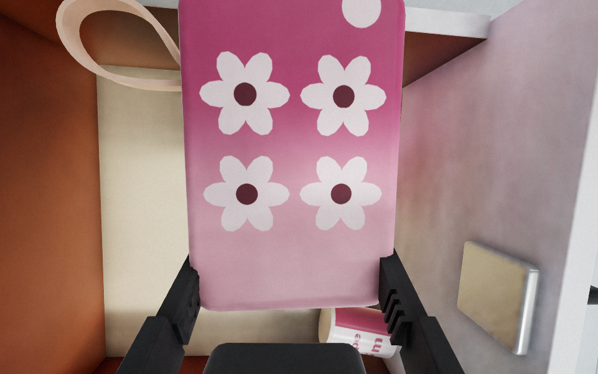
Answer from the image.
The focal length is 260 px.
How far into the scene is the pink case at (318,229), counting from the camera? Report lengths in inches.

4

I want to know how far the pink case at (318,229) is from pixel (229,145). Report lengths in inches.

2

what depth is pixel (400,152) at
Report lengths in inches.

10

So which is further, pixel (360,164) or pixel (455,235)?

pixel (455,235)

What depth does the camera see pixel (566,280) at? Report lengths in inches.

4

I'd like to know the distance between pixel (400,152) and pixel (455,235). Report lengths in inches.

4

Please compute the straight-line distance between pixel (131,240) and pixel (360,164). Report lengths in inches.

9

